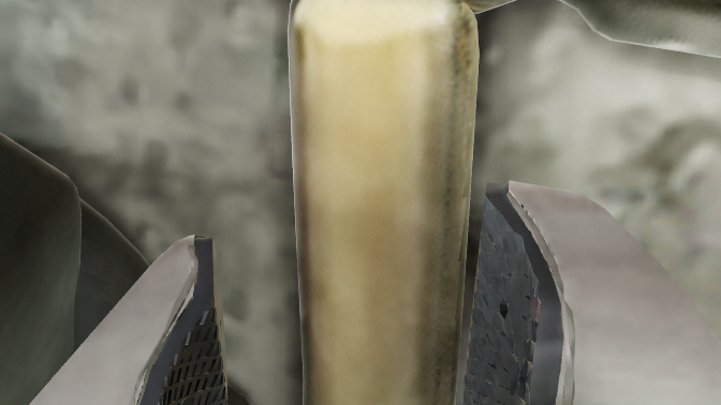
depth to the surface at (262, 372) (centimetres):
16.9
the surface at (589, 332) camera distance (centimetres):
8.4
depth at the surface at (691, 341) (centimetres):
8.3
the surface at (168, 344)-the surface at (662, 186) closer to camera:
surface at (168, 344)
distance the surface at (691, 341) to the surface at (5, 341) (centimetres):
9.2
